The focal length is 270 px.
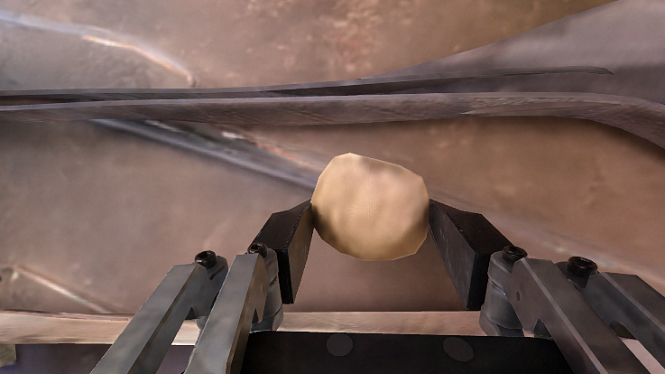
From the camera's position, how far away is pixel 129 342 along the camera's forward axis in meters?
0.041

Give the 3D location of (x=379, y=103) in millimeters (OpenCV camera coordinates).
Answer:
(27, -48, 155)

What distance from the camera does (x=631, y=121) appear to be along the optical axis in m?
0.152

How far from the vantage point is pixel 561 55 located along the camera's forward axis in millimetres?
136

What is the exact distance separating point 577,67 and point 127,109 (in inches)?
10.05

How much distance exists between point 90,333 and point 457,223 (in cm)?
18.8

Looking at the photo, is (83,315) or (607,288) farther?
(83,315)

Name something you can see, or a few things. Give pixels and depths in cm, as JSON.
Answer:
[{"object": "long grey panel", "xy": [617, 63], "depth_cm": 13.6}]

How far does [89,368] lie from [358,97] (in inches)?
8.69

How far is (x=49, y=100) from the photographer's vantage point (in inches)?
7.39

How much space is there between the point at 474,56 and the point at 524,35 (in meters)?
0.023

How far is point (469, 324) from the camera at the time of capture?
0.143 meters

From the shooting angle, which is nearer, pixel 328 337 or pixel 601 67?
pixel 328 337

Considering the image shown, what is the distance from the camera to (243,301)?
4.8 centimetres

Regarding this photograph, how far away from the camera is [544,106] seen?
0.149 metres

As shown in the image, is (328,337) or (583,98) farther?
(583,98)

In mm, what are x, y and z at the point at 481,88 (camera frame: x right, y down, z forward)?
(84, -55, 152)

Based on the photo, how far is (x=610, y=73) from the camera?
138mm
